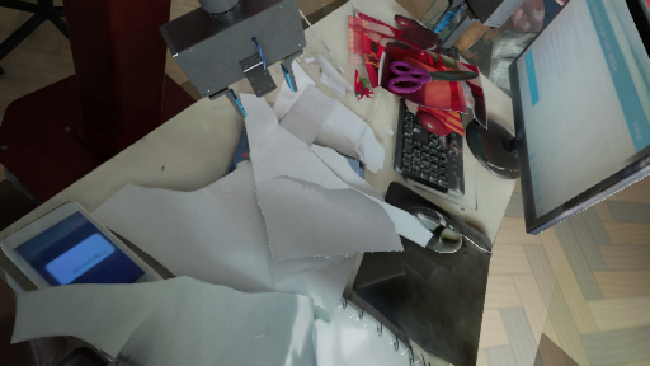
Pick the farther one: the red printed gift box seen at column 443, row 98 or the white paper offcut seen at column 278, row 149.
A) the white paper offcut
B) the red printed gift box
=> B) the red printed gift box
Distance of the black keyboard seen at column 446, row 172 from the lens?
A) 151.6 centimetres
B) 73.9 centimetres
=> B) 73.9 centimetres
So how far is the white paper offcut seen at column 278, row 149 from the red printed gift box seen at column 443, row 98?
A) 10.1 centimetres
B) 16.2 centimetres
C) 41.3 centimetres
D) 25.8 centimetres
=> C) 41.3 centimetres
